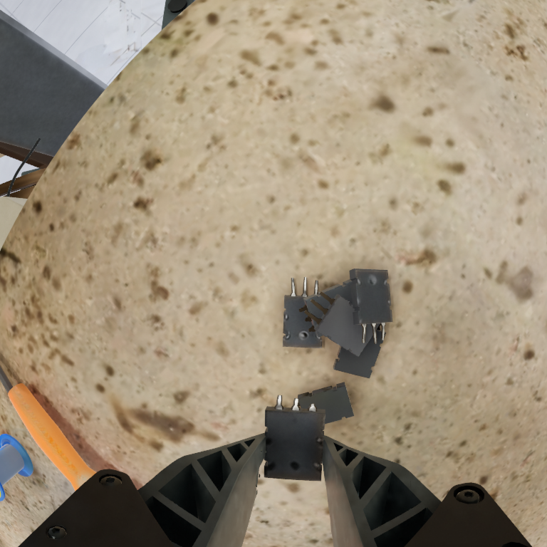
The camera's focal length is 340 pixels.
to point at the orange soldering iron at (50,438) how must the gripper move in left right and up down
(Unit: centimeters)
Left: 16 cm; down: 5 cm.

Exercise: find the lateral displacement from the fingertips to the black transistor at (371,312). (Unit: centimeters)
Right: 3 cm.

Moving forward 10 cm along where it's aimed, does the hand stay short of the black transistor at (371,312)? True or false?
False.

The orange soldering iron at (50,438) is how far from the camera, in centimeters?
16 cm.

need the TCP aimed at the black transistor at (371,312), camera frame up or down?
Up.

